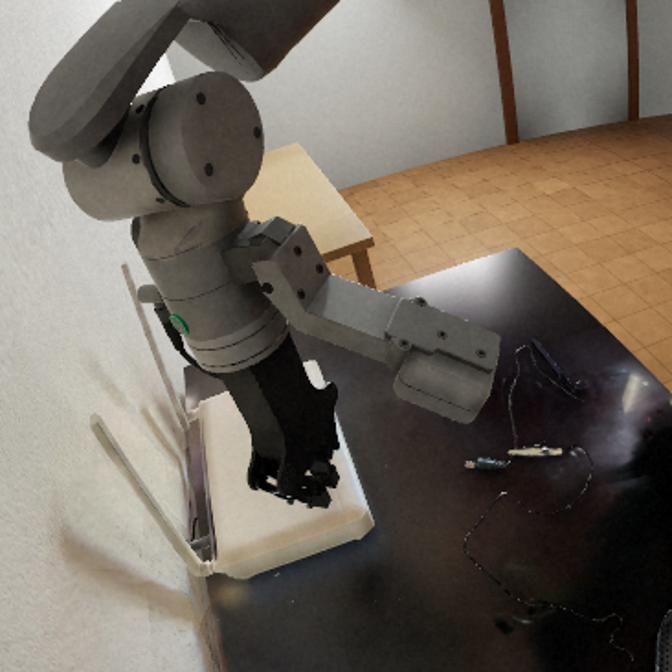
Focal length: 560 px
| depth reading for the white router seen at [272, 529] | 0.405 m. |
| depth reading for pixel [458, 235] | 2.251 m. |
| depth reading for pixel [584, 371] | 0.498 m. |
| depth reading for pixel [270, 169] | 2.120 m. |
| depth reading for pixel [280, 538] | 0.400 m. |
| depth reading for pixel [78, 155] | 0.199 m. |
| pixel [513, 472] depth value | 0.431 m. |
